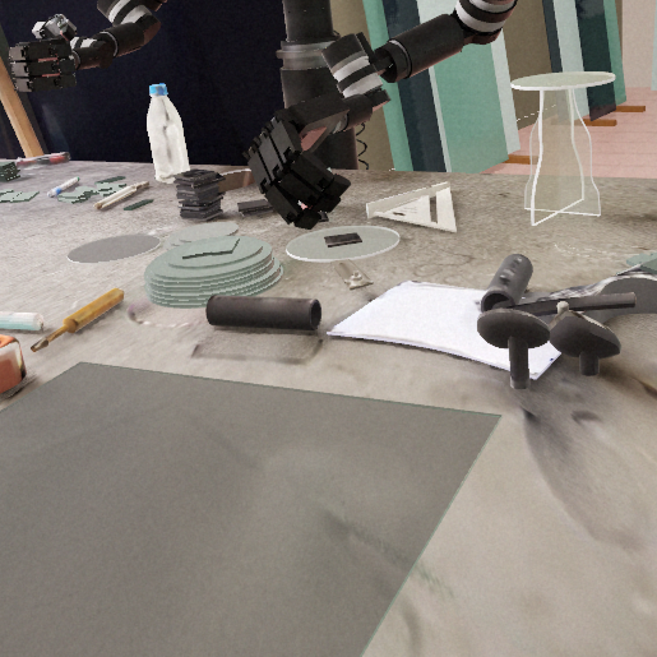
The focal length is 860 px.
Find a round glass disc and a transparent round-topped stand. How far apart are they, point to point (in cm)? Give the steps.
Round glass disc: pixel (101, 246), depth: about 140.2 cm
Transparent round-topped stand: pixel (568, 144), depth: about 129.5 cm
Offset across the image: about 75.0 cm
Depth offset = 140.2 - 129.5 = 10.7 cm
Total distance = sqrt(offset across the image^2 + depth offset^2) = sqrt(75.0^2 + 10.7^2) = 75.8 cm
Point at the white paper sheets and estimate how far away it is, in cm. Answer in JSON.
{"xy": [411, 300], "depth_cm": 103.6}
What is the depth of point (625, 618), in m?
0.519
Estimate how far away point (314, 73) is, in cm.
204.8
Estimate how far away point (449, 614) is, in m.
0.536
